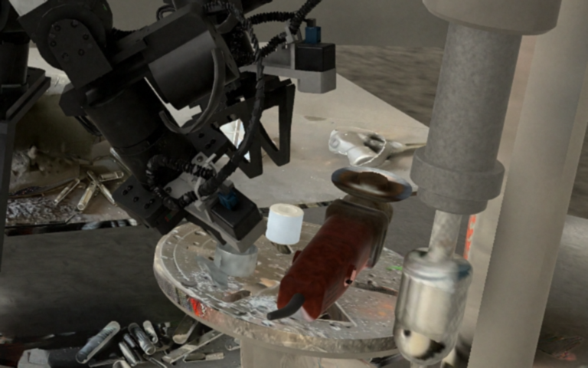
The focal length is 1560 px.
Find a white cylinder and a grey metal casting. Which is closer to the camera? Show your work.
White cylinder: at (289, 216), depth: about 155.7 cm
Grey metal casting: at (354, 140), depth: about 239.6 cm
Comparison: 155.7 < 239.6
Closer to the camera: white cylinder
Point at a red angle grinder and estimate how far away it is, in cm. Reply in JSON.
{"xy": [305, 297], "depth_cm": 138.8}
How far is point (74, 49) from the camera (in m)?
1.254
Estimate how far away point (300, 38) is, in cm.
152.7
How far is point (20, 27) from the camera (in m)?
1.776
